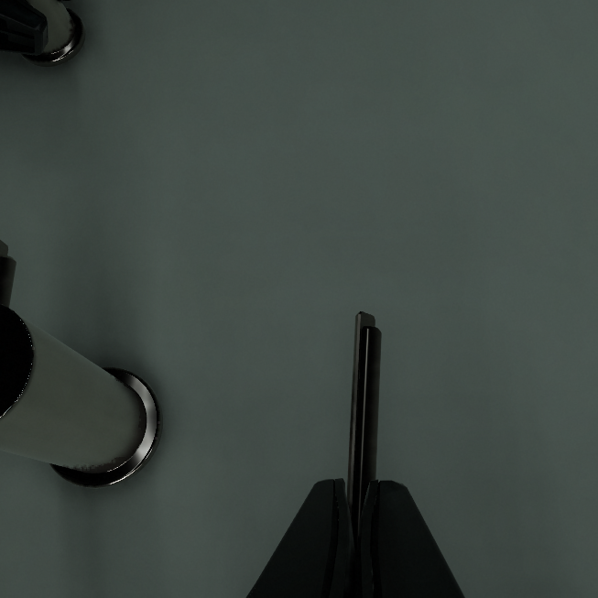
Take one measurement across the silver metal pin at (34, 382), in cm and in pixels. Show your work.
True size ≈ 2.0 cm
Edge pixels: (9, 452), (51, 336)
Size in the image = √((51 - 9)² + (452 - 336)²) = 123 px
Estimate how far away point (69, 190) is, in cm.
19.7
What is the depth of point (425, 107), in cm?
20.5
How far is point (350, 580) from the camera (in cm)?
7.8
